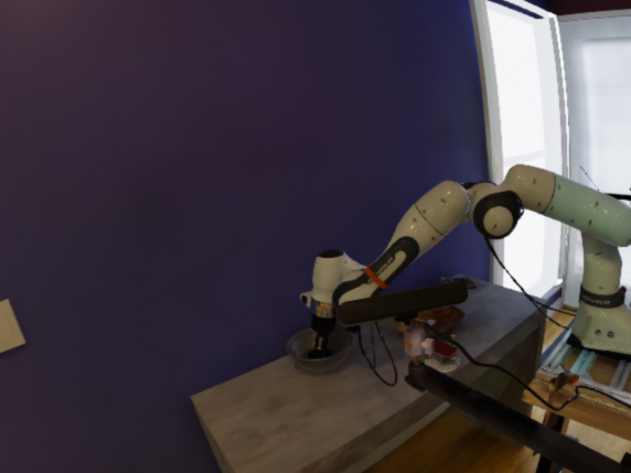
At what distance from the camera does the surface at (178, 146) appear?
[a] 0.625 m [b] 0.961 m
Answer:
[b]
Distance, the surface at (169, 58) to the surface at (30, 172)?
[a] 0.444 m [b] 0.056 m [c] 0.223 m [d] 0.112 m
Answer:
[a]
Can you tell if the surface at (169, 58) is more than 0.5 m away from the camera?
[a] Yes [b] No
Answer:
[a]
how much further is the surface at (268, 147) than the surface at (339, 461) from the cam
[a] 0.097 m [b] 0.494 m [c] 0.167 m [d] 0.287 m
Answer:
[d]
